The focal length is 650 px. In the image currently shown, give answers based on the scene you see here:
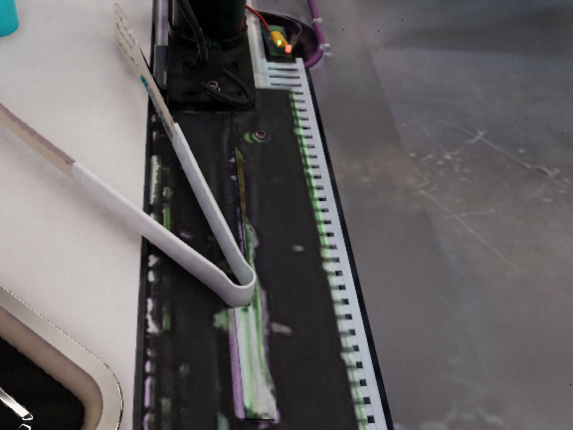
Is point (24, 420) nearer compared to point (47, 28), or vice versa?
point (24, 420)

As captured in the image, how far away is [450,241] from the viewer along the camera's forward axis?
1.480 ft

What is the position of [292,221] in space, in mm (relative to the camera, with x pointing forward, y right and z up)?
(443, 4, -4)

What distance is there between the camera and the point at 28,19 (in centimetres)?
56.2

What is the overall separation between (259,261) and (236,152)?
0.317 feet

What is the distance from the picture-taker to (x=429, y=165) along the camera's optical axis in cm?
50.1

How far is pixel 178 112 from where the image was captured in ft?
1.65

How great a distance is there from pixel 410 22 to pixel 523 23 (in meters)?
0.12

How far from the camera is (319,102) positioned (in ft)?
1.76

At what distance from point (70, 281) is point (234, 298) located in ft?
0.33

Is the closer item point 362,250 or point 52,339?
point 52,339

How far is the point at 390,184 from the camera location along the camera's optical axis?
48.1 centimetres

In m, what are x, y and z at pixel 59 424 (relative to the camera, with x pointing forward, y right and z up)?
(0.328, -0.117, -0.108)

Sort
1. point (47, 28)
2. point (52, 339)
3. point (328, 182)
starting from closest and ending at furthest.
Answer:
1. point (52, 339)
2. point (328, 182)
3. point (47, 28)

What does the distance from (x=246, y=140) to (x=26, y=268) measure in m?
0.19

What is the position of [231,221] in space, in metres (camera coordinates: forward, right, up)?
(0.435, -0.037, -0.004)

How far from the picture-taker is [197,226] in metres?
0.43

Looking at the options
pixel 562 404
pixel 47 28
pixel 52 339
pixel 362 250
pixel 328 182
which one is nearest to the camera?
pixel 52 339

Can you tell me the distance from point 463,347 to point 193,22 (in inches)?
11.79

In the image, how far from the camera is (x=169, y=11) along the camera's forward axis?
0.58 m

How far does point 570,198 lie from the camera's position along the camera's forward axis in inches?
19.60

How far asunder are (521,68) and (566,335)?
0.966 ft

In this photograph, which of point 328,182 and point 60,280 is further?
point 328,182
